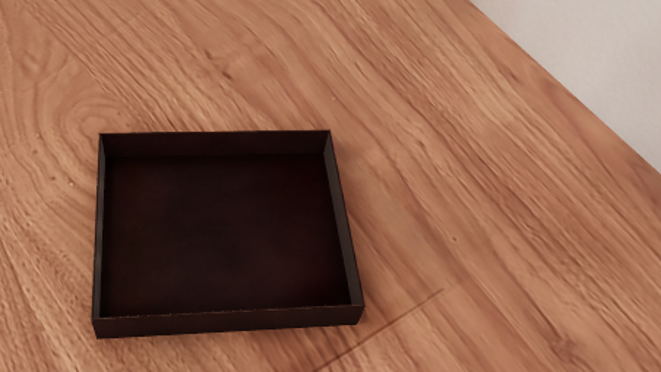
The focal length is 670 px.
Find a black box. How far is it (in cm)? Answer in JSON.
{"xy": [161, 226], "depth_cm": 36.5}
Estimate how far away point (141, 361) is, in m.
0.33
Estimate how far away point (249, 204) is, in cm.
37.7
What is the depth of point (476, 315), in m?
0.35
